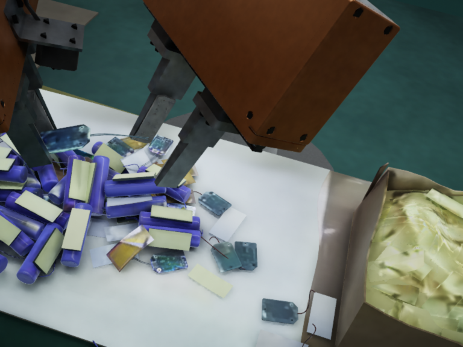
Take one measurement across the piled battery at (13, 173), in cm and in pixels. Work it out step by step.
Real span ≈ 2.5 cm
Opposite edges: (13, 159), (13, 182)
Span in the image = 182 − 159 = 23 px
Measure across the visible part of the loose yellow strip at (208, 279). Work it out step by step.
Real span ≈ 4.4 cm
Opposite edges: (192, 269), (228, 292)
Span in the image = √((228 − 192)² + (292 − 269)²) = 43 px
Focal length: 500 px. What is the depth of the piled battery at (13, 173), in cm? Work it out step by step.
Distance from the camera = focal length × real span ÷ span in the image = 500 × 2.5 ÷ 23 = 54.3 cm
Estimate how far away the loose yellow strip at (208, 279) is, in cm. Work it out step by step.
Distance from the camera = focal length × real span ÷ span in the image = 500 × 4.4 ÷ 43 = 51.2 cm
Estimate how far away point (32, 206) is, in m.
0.52
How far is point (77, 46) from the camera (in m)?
0.29
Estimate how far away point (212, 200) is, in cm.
59.4
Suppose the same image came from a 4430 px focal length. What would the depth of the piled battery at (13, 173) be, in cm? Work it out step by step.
Distance from the camera = focal length × real span ÷ span in the image = 4430 × 2.5 ÷ 23 = 481.5 cm
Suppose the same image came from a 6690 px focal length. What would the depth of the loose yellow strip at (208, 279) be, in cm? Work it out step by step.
Distance from the camera = focal length × real span ÷ span in the image = 6690 × 4.4 ÷ 43 = 684.6 cm
